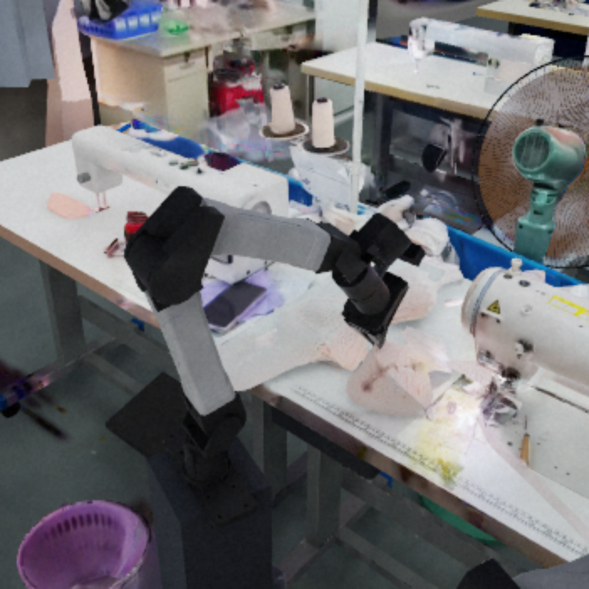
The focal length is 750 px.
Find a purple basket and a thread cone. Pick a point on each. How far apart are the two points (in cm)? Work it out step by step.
Purple basket: at (69, 549), depth ~ 174.9 cm
Thread cone: at (281, 118), depth ~ 175.1 cm
Gap across the image ~ 112.0 cm
Depth gap = 175.1 - 174.9 = 0.2 cm
Total distance = sqrt(gap across the image**2 + depth gap**2) = sqrt(112.0**2 + 0.2**2) = 112.0 cm
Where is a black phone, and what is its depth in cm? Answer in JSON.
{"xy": [242, 302], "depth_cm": 148.2}
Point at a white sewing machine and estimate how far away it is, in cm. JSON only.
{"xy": [573, 343], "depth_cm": 104.2}
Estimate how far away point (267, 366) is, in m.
1.31
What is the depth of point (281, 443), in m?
1.89
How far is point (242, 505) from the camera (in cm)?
105.0
